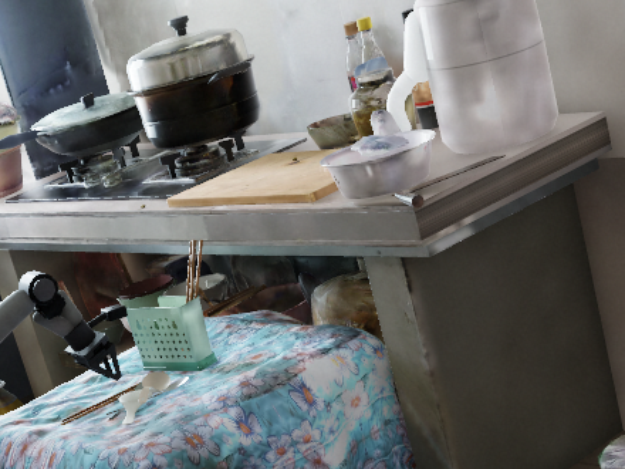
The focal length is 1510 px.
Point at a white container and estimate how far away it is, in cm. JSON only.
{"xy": [506, 85], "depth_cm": 292.4}
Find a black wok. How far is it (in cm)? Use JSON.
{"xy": [107, 112], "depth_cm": 379.0}
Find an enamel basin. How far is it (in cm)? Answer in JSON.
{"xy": [367, 174], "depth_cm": 284.4}
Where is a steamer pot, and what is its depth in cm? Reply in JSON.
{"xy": [220, 104], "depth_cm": 345.3}
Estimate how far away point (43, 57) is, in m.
4.169
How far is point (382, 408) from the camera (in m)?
3.074
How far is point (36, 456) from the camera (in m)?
2.969
